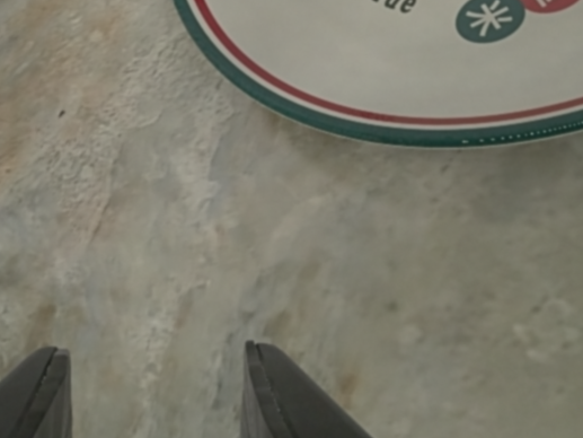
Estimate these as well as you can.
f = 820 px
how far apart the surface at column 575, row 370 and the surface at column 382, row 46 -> ~0.092 metres
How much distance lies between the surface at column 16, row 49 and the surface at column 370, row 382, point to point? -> ~0.186 metres
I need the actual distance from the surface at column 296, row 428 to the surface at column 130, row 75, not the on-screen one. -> ~0.219 metres
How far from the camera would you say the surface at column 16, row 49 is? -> ~0.302 metres
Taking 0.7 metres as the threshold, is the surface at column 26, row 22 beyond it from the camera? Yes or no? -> no
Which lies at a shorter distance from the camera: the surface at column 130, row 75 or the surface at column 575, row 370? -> the surface at column 575, row 370
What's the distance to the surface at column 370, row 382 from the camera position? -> ~0.211 metres
